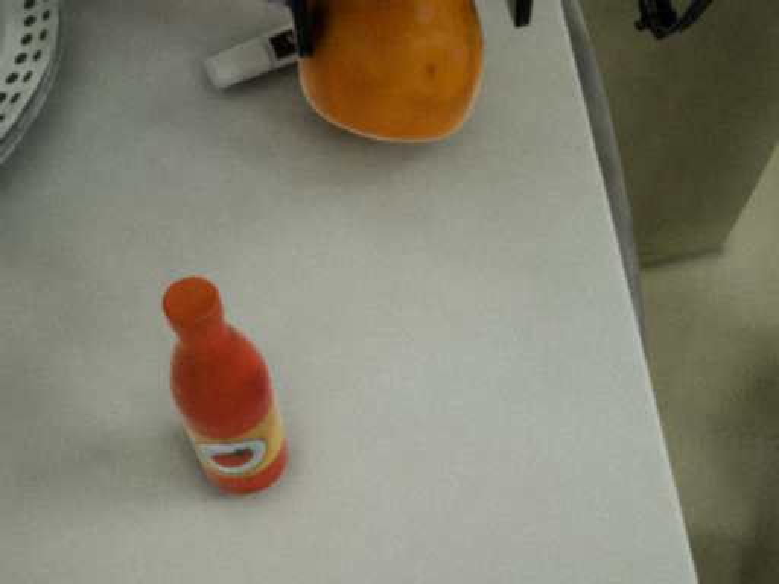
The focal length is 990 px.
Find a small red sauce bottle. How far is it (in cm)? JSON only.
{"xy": [238, 373], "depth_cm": 30.0}
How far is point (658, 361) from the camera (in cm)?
136.0
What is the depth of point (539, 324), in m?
0.40
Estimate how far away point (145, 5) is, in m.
0.51
